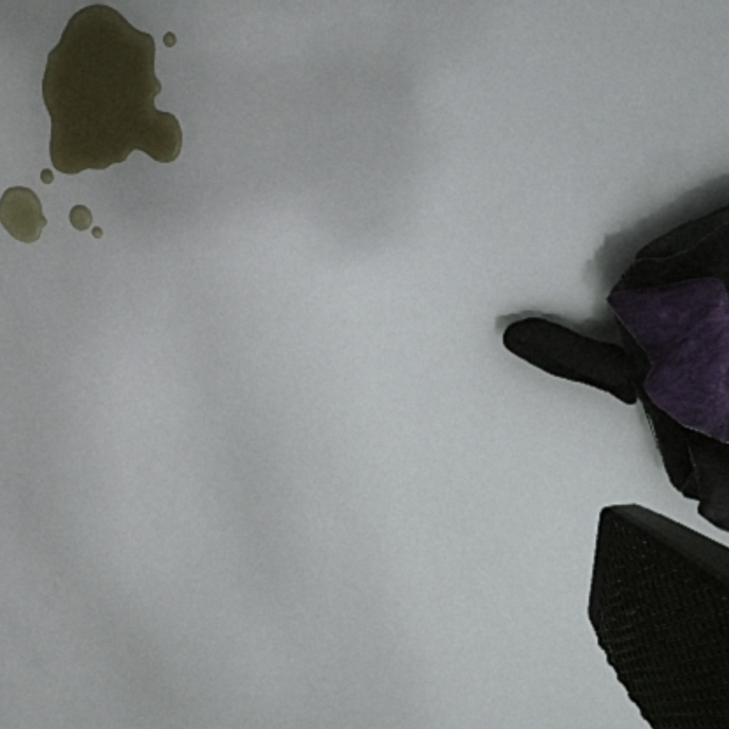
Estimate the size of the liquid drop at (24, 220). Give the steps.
True size: about 2.1 cm
Opposite edges: (8, 187), (35, 241)
Apparent size = sqrt((35 - 8)^2 + (241 - 187)^2) = 60 px
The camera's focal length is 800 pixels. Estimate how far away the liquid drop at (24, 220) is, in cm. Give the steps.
Depth = focal length * true size / apparent size = 800 * 2.1 / 60 = 28.0 cm
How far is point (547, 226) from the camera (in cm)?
24.6
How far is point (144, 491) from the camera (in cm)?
31.7
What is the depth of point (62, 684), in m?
0.363
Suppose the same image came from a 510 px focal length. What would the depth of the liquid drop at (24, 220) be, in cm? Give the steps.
Depth = focal length * true size / apparent size = 510 * 2.1 / 60 = 17.9 cm
